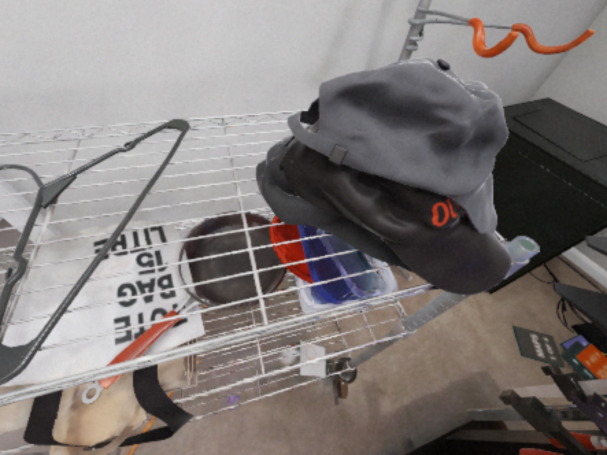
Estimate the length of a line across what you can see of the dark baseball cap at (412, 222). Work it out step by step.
Real span ≈ 28.3 cm
Endpoints: (294, 144), (501, 281)
Span in the image = √((501 - 294)² + (281 - 144)²) = 248 px
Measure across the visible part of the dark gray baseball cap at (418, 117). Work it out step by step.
Real span ≈ 11.6 cm
Endpoints: (389, 179), (445, 61)
Span in the image = √((445 - 389)² + (179 - 61)²) = 131 px
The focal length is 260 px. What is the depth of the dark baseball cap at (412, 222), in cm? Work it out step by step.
Distance from the camera = focal length × real span / span in the image = 260 × 28.3 / 248 = 29.7 cm
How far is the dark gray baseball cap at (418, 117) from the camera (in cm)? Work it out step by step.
Distance from the camera = focal length × real span / span in the image = 260 × 11.6 / 131 = 23.0 cm
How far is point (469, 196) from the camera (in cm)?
25.0
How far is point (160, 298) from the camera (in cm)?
52.9
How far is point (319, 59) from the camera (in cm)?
78.4
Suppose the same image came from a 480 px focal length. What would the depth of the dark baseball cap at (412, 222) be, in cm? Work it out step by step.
Distance from the camera = focal length × real span / span in the image = 480 × 28.3 / 248 = 54.8 cm
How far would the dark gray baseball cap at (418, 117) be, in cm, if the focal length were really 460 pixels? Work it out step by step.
Distance from the camera = focal length × real span / span in the image = 460 × 11.6 / 131 = 40.7 cm
